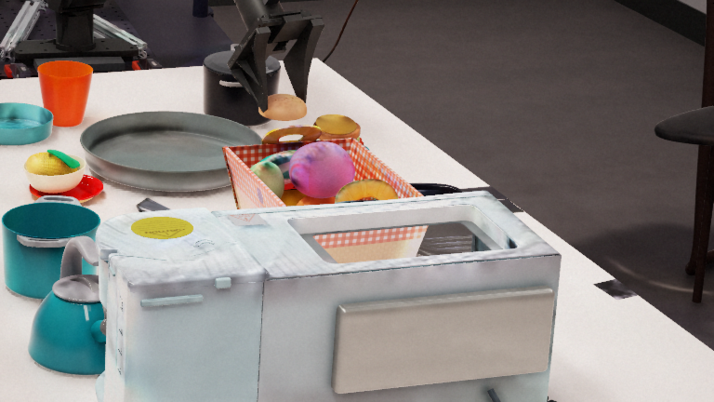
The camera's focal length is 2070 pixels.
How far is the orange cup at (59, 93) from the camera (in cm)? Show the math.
Real span ≈ 6.8 cm
Edge pixels: (40, 93), (89, 93)
Span in pixels = 89 - 40 = 49 px
Depth = focal length * real span / span in pixels = 2070 * 6.8 / 49 = 287.3 cm
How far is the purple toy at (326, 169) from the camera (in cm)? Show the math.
Real span ≈ 8.2 cm
Edge pixels: (289, 169), (354, 169)
Span in pixels = 354 - 289 = 65 px
Depth = focal length * real span / span in pixels = 2070 * 8.2 / 65 = 261.1 cm
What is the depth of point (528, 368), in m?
2.10
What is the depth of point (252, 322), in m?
1.98
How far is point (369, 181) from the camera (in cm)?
243.9
